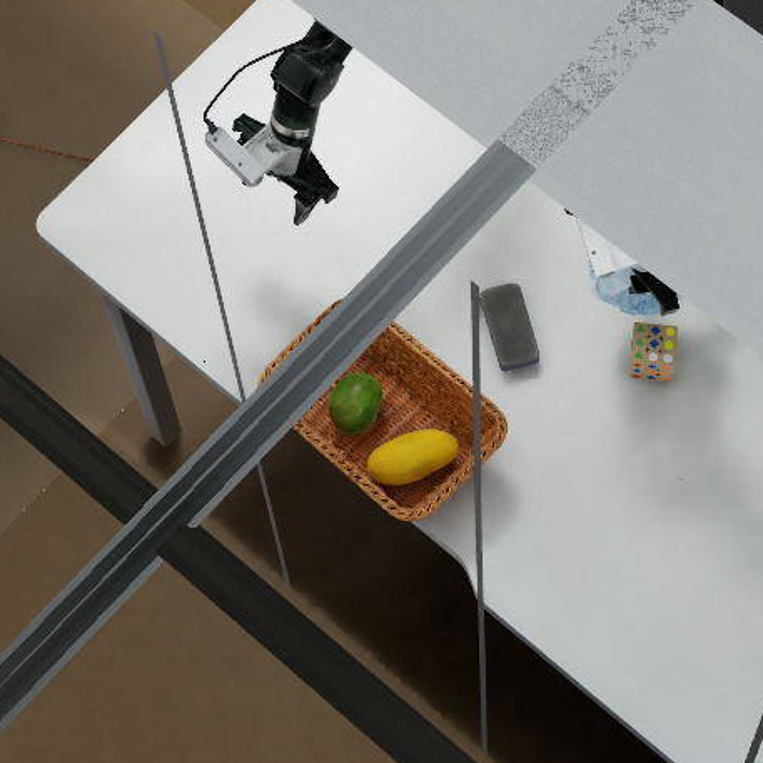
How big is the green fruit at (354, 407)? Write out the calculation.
Actual size ≈ 7.6 cm
Edge pixels: (354, 374), (354, 434)
Size in pixels = 434 - 374 = 60 px
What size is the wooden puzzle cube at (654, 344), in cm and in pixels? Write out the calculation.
Actual size ≈ 7.5 cm
Edge pixels: (651, 380), (656, 323)
Size in pixels = sqrt((656 - 651)^2 + (380 - 323)^2) = 57 px
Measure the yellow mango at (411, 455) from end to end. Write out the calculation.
Actual size ≈ 11.3 cm
Edge pixels: (372, 475), (452, 435)
Size in pixels = sqrt((452 - 372)^2 + (475 - 435)^2) = 89 px
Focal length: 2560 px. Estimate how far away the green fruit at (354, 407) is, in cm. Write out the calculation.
Distance = focal length * actual size / size in pixels = 2560 * 7.6 / 60 = 324.3 cm
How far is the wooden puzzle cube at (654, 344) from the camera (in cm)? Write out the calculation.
Distance = focal length * actual size / size in pixels = 2560 * 7.5 / 57 = 336.8 cm
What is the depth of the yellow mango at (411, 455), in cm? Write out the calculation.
Distance = focal length * actual size / size in pixels = 2560 * 11.3 / 89 = 325.0 cm
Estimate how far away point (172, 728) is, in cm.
394.5
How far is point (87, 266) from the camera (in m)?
3.429
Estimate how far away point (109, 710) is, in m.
3.964
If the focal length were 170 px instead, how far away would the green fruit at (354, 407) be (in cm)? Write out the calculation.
Distance = focal length * actual size / size in pixels = 170 * 7.6 / 60 = 21.5 cm
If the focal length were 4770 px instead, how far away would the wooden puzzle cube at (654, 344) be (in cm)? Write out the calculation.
Distance = focal length * actual size / size in pixels = 4770 * 7.5 / 57 = 627.6 cm
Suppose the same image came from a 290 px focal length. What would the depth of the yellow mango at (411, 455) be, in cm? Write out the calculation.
Distance = focal length * actual size / size in pixels = 290 * 11.3 / 89 = 36.8 cm
